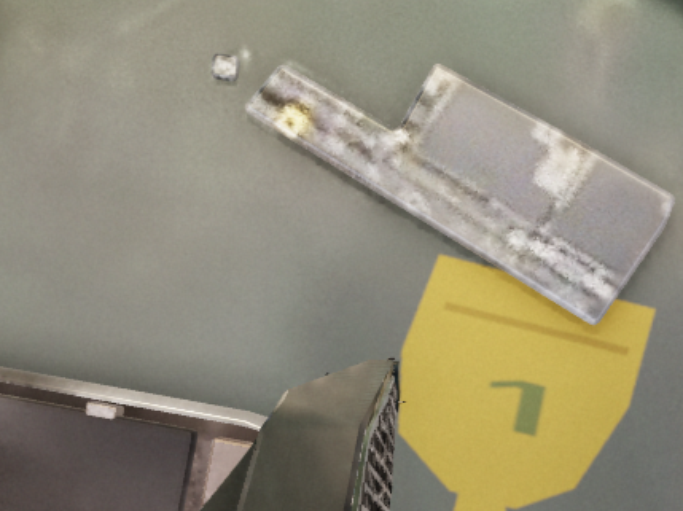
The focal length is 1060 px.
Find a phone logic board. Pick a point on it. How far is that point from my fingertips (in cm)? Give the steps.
Where the fingertips would meet: pixel (541, 383), depth ≈ 10.6 cm
Phone logic board: pixel (532, 212), depth ≈ 17.2 cm
Ahead = object depth - fingertip depth = 17.2 - 10.6 = 6.6 cm
Right of the fingertips ≈ 0.6 cm
Down from the fingertips ≈ -2.5 cm
Total distance = √(ahead² + right² + down²) = √(6.6² + 0.6² + (-2.5)²) = 7.1 cm
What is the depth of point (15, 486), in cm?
16.9
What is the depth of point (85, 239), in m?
0.177
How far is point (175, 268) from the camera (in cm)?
17.7
